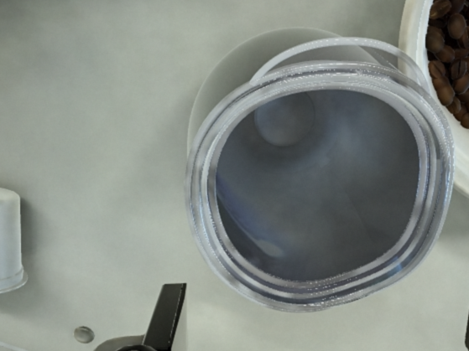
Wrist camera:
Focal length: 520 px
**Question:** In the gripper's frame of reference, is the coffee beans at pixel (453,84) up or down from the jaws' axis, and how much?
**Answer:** Up: 6.1 cm

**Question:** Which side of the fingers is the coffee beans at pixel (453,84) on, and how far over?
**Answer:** Right: 7.5 cm

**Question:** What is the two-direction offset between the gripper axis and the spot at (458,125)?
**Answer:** Right: 7.9 cm / up: 4.2 cm

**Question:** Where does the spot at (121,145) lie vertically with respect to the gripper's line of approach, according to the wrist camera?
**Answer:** Up: 3.0 cm

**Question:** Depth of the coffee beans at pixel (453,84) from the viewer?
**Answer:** 24.2 cm

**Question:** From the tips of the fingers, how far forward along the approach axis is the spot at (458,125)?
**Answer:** 9.2 cm

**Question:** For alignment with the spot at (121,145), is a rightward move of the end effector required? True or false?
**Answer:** False

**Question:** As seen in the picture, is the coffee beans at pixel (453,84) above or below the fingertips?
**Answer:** Above

